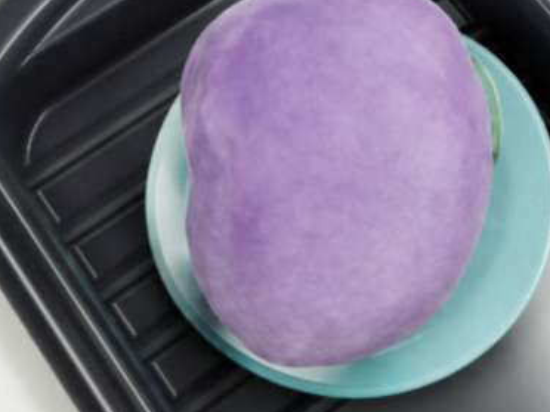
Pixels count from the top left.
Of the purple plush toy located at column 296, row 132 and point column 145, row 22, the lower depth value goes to the purple plush toy located at column 296, row 132.
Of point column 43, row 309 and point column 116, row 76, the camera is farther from point column 116, row 76.
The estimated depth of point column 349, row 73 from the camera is 165 mm.
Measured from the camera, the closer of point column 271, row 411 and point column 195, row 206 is point column 195, row 206.
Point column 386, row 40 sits 169 mm from the camera.
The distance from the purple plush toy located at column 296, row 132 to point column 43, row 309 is 70 mm.
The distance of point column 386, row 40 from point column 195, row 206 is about 51 mm.
